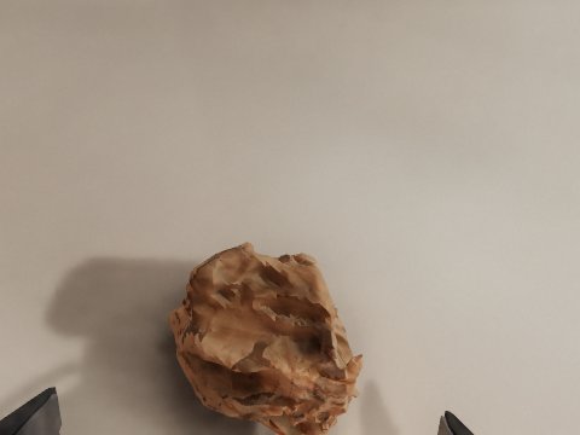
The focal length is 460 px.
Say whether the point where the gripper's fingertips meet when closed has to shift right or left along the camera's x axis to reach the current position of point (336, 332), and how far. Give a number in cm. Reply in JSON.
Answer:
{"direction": "right", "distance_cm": 2.2}

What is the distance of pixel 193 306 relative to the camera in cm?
11.6

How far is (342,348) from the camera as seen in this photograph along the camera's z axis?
0.13m

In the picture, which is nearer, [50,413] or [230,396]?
[50,413]

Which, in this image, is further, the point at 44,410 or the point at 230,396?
the point at 230,396

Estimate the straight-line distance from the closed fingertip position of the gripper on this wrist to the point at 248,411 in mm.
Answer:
17

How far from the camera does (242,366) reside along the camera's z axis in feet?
0.35

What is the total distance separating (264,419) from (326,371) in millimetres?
34

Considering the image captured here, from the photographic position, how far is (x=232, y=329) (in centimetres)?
11.2

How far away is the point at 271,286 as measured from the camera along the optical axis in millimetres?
115

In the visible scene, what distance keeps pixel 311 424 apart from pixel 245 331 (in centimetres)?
3.7

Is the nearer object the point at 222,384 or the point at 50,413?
the point at 50,413

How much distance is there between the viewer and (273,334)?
0.11m

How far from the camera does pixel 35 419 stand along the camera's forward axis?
89mm

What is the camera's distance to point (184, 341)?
12.2 centimetres

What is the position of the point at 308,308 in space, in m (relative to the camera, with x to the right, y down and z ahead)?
(0.004, 0.022, 0.110)

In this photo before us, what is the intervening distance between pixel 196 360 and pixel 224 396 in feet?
0.04

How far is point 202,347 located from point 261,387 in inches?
0.95

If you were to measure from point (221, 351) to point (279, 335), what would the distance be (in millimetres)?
14

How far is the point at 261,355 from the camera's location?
0.11 meters

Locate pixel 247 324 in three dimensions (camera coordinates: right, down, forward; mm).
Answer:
(-10, 26, 112)

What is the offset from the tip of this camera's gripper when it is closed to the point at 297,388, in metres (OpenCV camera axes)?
(0.010, -0.003, 0.009)

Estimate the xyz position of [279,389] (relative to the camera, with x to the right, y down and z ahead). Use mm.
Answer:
(-3, 45, 119)

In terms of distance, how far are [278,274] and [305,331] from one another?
0.049 ft
